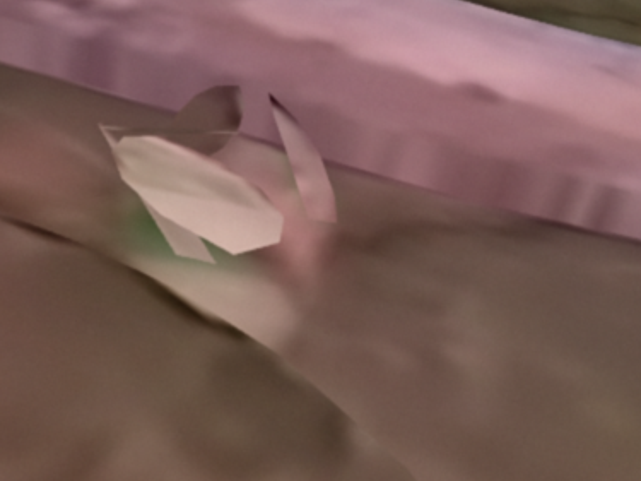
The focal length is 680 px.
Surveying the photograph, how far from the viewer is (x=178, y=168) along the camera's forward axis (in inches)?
4.38

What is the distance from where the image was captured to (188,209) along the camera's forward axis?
99mm

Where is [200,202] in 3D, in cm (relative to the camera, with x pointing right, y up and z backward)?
(-1.8, 0.6, -10.2)

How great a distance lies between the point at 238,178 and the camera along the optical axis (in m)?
0.11

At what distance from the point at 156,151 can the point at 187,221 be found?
0.085ft

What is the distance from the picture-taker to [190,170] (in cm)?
11.2

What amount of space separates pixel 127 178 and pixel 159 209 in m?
0.01

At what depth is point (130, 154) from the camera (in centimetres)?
11.2

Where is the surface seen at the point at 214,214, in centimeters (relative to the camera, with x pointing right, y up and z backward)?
(-1.5, 0.4, -9.9)

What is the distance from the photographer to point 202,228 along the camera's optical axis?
9.4cm

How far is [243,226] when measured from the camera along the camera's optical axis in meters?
0.10

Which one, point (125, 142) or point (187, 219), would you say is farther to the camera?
point (125, 142)

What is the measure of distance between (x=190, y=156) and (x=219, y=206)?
0.02 m

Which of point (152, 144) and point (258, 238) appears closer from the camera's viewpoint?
point (258, 238)

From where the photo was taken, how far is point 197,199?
10.2cm

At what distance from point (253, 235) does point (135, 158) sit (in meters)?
0.03
